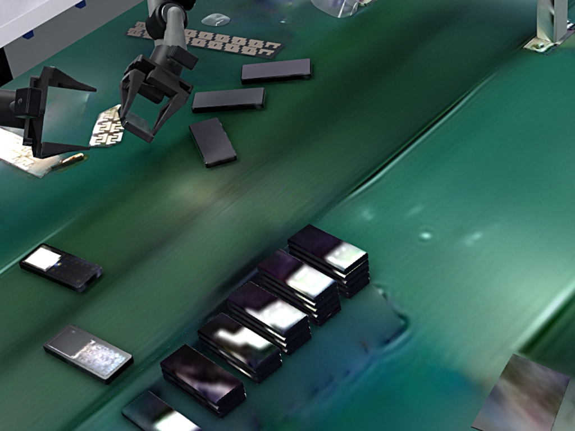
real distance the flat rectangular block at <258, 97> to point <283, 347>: 2.0ft
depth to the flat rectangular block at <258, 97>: 6.6ft
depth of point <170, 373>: 4.9ft
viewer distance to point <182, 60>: 5.9ft
